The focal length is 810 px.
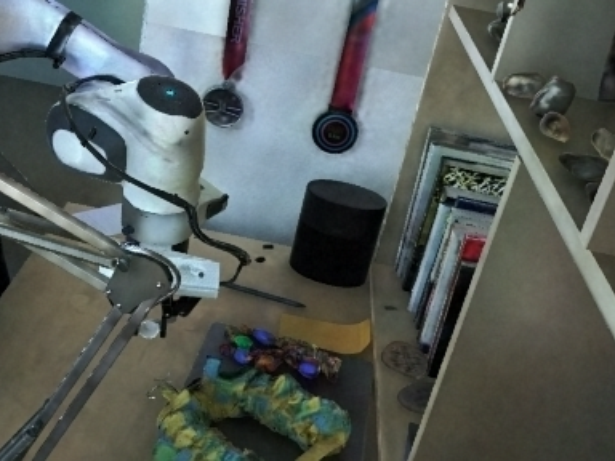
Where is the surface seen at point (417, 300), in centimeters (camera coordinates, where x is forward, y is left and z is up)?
(134.5, -18.0, -11.4)

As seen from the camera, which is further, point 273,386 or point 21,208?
point 21,208

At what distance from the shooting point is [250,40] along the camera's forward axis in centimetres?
142.6

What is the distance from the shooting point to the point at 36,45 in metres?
0.955

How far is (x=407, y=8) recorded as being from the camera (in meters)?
1.391

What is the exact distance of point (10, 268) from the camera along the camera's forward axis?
2568 mm

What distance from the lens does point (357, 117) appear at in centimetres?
148.3

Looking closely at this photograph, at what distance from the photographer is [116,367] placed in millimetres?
1101

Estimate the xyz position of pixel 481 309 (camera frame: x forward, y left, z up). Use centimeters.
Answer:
(82.4, -17.4, -7.9)

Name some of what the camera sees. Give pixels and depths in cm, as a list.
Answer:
- silver desk lamp (144, 272): 61.3 cm
- tall book (460, 140): 134.6 cm
- black cylindrical speaker (340, 218): 134.5 cm
- medal (338, 135): 149.5 cm

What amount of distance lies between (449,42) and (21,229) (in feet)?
2.885

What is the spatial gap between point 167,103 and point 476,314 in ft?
1.245

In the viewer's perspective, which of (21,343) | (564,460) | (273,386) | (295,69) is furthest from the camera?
(295,69)

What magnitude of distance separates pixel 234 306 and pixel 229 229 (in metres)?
0.336

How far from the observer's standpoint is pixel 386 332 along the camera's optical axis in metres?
1.290

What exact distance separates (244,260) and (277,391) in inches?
9.37

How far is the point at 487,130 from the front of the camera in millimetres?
1360

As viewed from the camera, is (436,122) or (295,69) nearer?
(436,122)
